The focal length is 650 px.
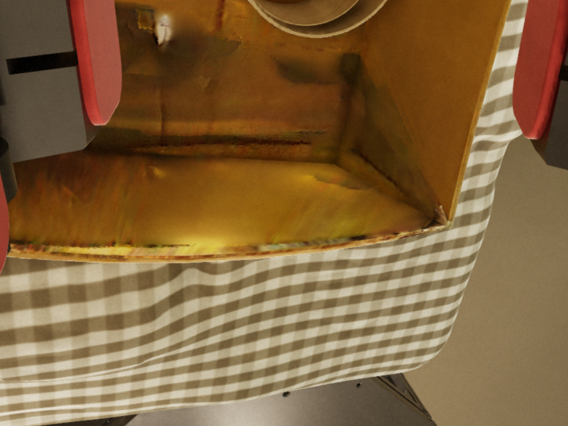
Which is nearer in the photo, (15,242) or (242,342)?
(15,242)

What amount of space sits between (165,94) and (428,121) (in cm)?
13.6

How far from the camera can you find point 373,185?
0.355 metres

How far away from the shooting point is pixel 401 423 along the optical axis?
1087 millimetres

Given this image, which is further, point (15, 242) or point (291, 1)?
point (291, 1)

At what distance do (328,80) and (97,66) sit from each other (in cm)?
23.8

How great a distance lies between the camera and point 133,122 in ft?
1.138

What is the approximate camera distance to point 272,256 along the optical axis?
27.8 centimetres

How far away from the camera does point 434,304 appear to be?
1.592 feet

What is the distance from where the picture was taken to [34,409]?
0.407 m

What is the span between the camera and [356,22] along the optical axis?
30.7 centimetres

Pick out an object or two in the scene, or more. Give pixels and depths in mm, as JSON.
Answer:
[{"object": "beige cardboard tape ring", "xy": [327, 18], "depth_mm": 306}]

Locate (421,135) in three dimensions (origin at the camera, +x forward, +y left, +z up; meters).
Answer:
(0.314, -0.066, 0.037)

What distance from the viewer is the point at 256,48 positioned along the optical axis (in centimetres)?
34.3

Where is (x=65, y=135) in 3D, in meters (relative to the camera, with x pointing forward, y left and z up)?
(0.134, 0.045, 0.016)

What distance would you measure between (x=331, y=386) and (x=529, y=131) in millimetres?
880

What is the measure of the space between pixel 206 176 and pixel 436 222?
0.120 meters

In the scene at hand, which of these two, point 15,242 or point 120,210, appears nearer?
point 15,242
